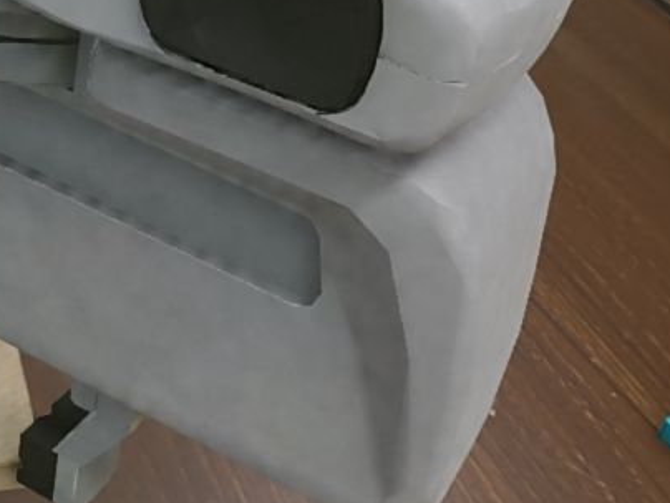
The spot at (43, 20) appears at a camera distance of 16 cm.
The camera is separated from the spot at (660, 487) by 36 cm.
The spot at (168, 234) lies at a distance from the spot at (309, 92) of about 5 cm.
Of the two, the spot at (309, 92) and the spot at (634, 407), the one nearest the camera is the spot at (309, 92).
